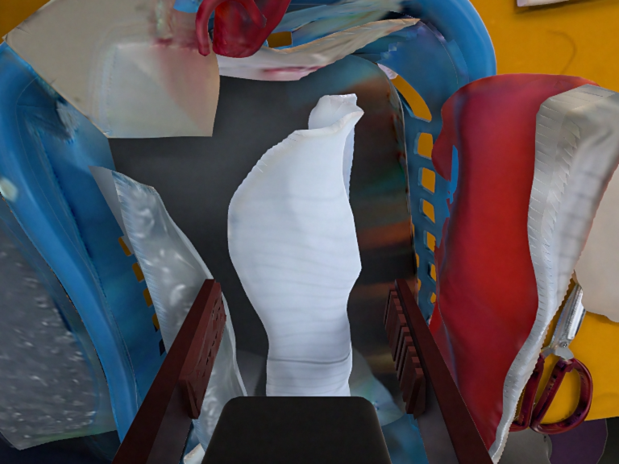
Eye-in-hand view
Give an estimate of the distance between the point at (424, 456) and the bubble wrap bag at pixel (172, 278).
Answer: 205 mm
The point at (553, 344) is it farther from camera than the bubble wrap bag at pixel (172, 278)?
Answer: Yep
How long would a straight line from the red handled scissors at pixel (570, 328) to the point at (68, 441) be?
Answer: 384 mm
